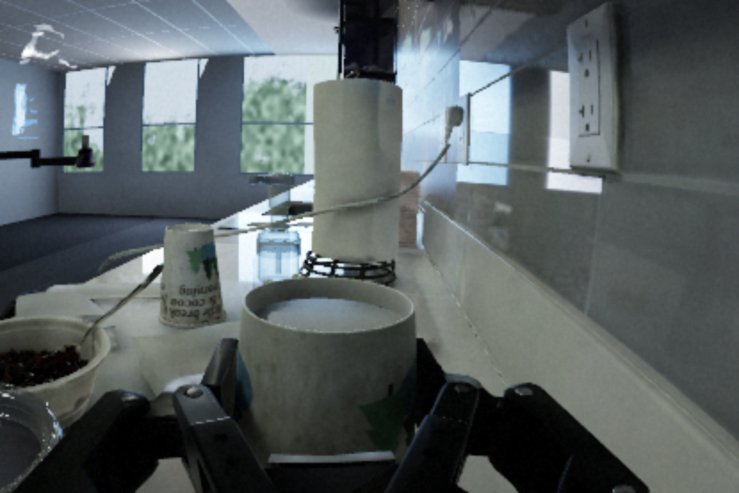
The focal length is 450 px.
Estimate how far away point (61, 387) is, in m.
0.266
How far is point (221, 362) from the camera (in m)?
0.144
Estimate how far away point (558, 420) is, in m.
0.099
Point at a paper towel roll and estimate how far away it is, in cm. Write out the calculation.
Position in the image: (346, 173)
Endpoints: (357, 78), (357, 202)
Span in the image = 202 − 78 = 124 px
Actual span ≈ 19.3 cm
Depth = focal length × actual span ÷ span in the image = 450 × 19.3 ÷ 124 = 70.0 cm
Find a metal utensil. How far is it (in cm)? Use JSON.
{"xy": [73, 351], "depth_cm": 32.6}
